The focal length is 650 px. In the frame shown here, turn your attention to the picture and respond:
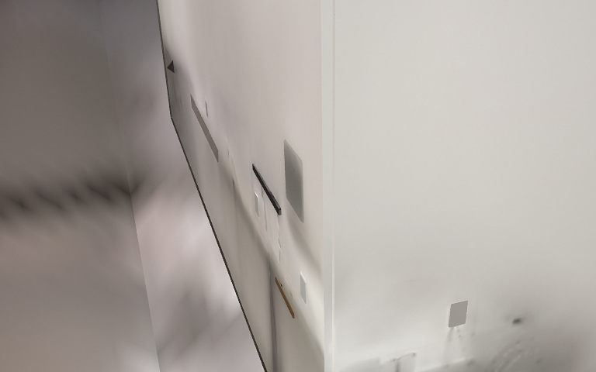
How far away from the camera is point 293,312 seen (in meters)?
3.069

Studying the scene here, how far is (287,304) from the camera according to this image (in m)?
3.140

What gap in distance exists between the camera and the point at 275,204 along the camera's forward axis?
9.877 feet

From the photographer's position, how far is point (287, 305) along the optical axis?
314.6 cm

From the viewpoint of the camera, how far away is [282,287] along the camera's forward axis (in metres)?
3.227

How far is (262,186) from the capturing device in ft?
10.632
